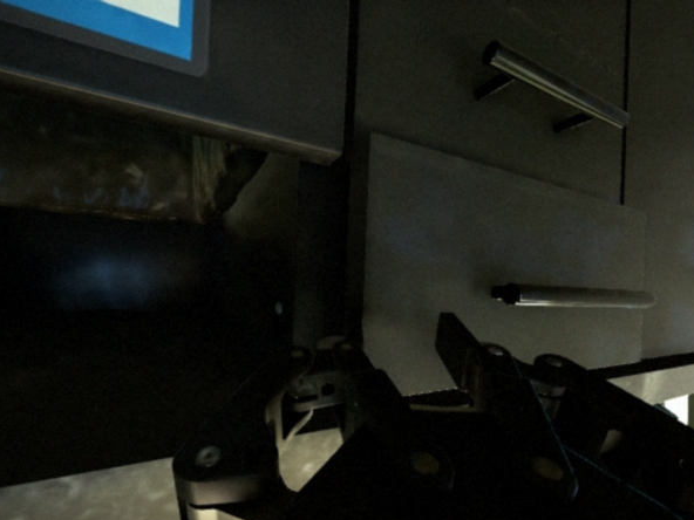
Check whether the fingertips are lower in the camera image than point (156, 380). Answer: no
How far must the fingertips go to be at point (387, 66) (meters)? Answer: 0.156
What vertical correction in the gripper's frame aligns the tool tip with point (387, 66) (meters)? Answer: 0.139 up
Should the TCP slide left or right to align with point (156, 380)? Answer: left
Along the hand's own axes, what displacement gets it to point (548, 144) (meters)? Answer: 0.141 to the right, then 0.100 up, then 0.135 forward
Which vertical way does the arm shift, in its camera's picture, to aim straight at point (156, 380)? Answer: down
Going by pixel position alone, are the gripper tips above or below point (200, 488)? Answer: above
